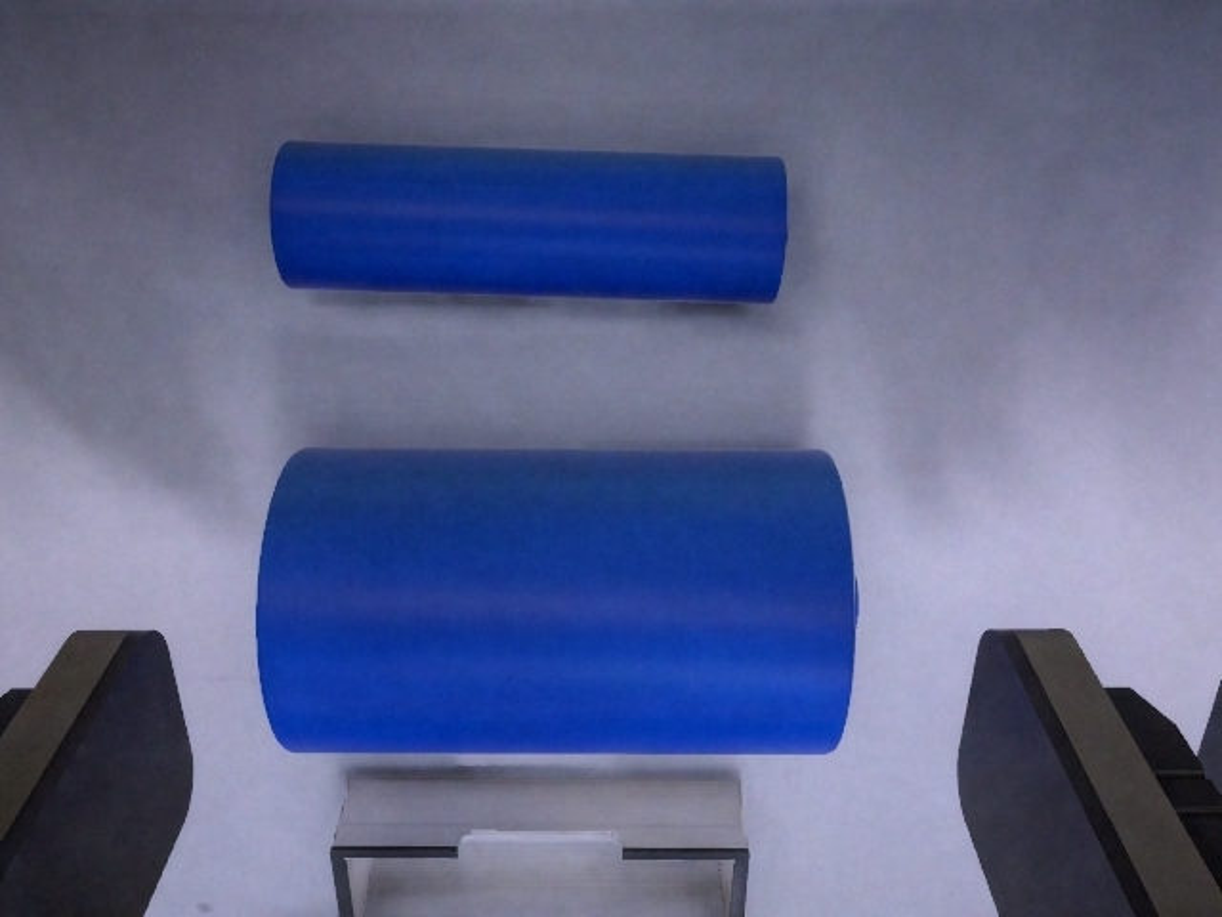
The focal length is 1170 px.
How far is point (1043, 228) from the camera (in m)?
0.12
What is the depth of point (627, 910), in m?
0.16
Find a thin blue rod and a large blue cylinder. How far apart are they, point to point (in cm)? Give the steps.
Thin blue rod: at (358, 205), depth: about 11.0 cm
Large blue cylinder: at (369, 577), depth: about 11.1 cm
Difference across the image: about 3.5 cm
Depth difference = 11.1 - 11.0 = 0.1 cm
Distance = sqrt(difference across the image^2 + depth difference^2) = sqrt(3.5^2 + 0.1^2) = 3.5 cm
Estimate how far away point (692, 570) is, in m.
0.11
